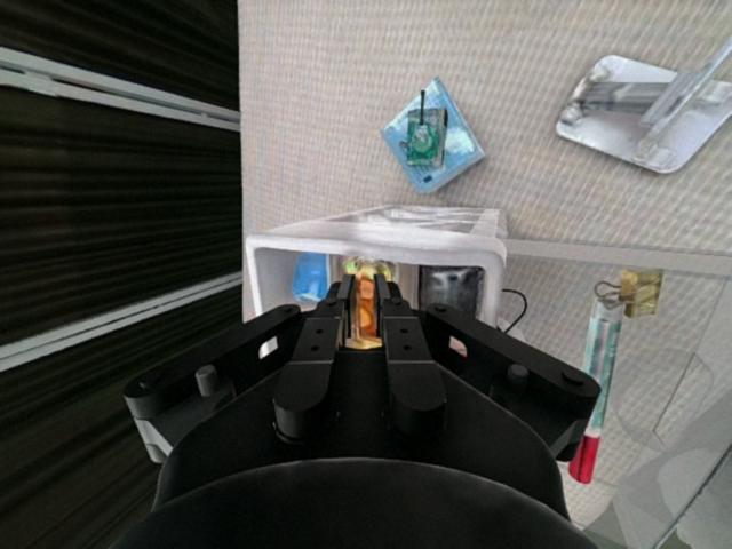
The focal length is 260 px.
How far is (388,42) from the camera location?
30.7cm

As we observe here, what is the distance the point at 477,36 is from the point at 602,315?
296 mm

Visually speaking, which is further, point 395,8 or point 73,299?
point 73,299

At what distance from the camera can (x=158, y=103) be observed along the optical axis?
667 mm

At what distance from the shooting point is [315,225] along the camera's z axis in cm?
18.5

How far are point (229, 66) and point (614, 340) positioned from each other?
1127 mm

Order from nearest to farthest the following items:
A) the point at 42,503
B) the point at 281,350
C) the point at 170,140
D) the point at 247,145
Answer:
1. the point at 281,350
2. the point at 247,145
3. the point at 42,503
4. the point at 170,140

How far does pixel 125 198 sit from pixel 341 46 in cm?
64.8

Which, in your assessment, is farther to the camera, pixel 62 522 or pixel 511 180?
pixel 62 522

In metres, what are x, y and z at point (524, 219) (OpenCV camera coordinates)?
(0.184, -0.065, 0.299)

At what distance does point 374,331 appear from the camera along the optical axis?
18.5 cm

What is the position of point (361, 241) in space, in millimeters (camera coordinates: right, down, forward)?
(-2, -18, 144)

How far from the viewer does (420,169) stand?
0.275 meters

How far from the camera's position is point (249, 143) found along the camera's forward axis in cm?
44.9

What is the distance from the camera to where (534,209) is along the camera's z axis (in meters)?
0.292

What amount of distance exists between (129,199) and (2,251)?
0.764 ft

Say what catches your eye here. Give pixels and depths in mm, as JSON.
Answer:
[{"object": "white phone stand", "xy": [621, 92], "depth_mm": 207}, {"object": "gold binder clip", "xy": [642, 299], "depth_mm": 164}]

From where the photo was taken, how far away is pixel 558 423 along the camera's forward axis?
0.216 feet
